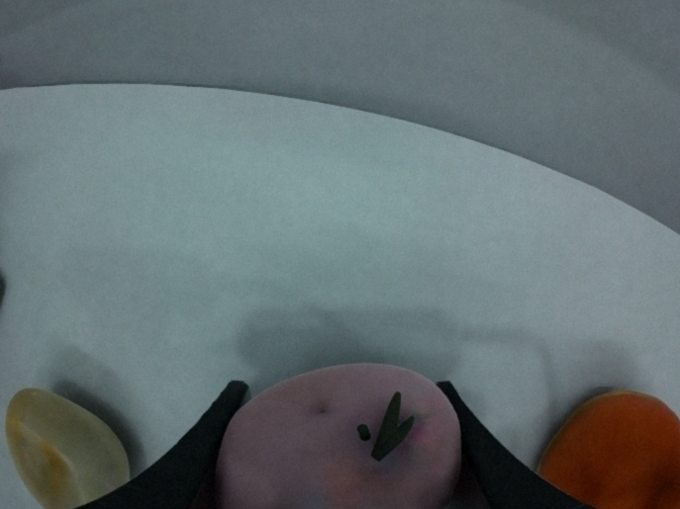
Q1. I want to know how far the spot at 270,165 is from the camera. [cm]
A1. 14.4

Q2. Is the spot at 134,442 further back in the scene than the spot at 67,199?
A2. No

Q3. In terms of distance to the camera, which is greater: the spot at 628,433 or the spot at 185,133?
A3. spot at 185,133

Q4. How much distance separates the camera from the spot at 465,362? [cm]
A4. 12.5

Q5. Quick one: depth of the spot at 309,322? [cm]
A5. 12.9

